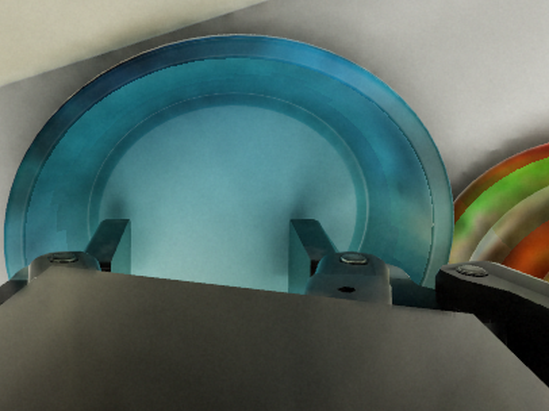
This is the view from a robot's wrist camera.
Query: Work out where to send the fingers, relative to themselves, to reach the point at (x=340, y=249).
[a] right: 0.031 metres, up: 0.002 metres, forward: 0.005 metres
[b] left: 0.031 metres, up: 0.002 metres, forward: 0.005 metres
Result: [a]
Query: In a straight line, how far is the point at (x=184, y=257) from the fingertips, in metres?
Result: 0.009 metres
